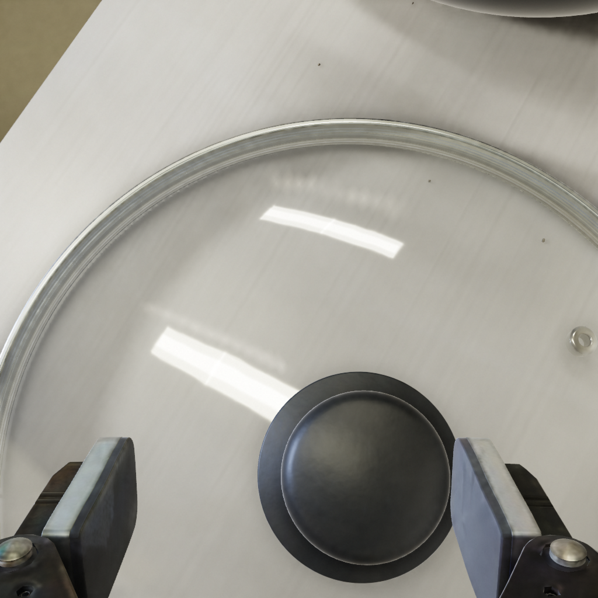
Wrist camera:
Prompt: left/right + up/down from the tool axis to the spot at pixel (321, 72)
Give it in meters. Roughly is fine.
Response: 0.01 right, then 0.09 up

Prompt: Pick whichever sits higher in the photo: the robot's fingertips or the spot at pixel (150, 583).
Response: the robot's fingertips

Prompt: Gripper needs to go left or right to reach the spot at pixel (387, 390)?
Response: right

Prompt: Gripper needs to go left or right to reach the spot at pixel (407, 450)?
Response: right

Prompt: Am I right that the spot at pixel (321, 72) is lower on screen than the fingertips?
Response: no

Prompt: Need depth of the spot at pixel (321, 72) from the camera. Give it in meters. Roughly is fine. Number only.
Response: 0.27

